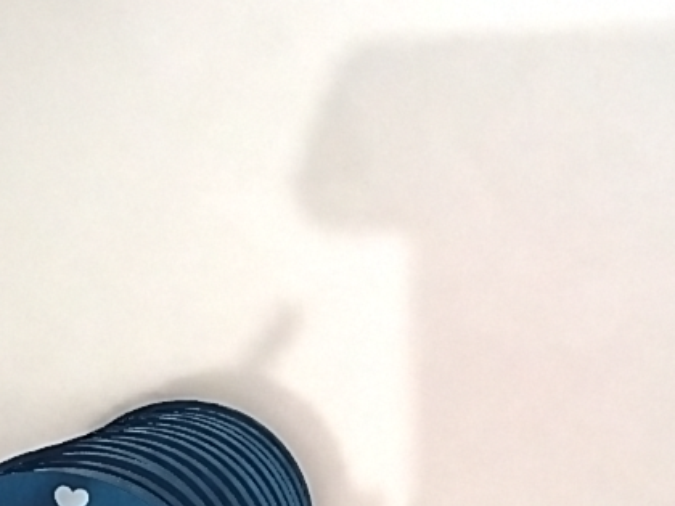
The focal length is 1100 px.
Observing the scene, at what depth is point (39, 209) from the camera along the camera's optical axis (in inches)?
7.03

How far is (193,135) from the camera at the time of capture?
176 millimetres

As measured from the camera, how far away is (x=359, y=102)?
17.3 centimetres

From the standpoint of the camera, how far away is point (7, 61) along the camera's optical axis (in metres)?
0.182

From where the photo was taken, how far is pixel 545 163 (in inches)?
6.59

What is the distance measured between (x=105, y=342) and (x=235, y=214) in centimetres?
2.8

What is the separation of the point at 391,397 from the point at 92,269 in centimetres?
5.0

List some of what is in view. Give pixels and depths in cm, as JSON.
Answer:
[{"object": "blue chip", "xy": [232, 445], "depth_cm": 15.3}]

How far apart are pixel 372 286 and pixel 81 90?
54 millimetres

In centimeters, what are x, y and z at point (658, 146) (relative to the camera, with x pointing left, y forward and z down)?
(-4.9, 16.5, -1.6)

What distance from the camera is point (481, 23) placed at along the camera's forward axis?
0.563 feet

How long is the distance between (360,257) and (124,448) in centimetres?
4.9

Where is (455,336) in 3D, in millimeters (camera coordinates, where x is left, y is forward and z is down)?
(-18, 166, 13)

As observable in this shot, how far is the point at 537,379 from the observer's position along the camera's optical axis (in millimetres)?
163

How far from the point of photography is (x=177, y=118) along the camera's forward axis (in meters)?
0.177
